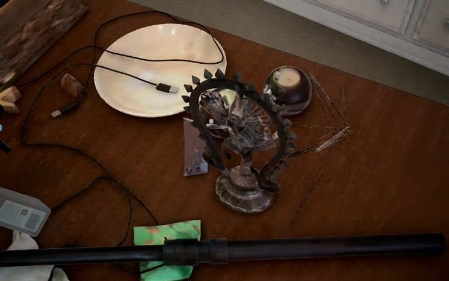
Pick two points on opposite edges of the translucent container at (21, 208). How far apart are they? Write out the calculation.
True size ≈ 4.8 cm
Edge pixels: (15, 230), (26, 195)
Size in the image = sqrt((26 - 15)^2 + (230 - 195)^2) = 37 px
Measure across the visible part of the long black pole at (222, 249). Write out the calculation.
True size ≈ 3.0 cm
Edge pixels: (222, 237), (222, 263)
Size in the image = 263 - 237 = 26 px
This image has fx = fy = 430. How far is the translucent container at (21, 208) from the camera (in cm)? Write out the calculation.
Depth = focal length * true size / size in the image = 430 * 4.8 / 37 = 55.8 cm
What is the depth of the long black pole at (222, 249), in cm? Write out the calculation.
Depth = focal length * true size / size in the image = 430 * 3.0 / 26 = 49.6 cm
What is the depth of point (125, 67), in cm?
76.1
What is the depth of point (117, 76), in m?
0.745
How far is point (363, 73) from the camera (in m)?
1.800
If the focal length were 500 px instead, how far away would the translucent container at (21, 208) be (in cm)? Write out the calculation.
Depth = focal length * true size / size in the image = 500 * 4.8 / 37 = 64.9 cm
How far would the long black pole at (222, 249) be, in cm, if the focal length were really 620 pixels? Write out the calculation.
Depth = focal length * true size / size in the image = 620 * 3.0 / 26 = 71.5 cm
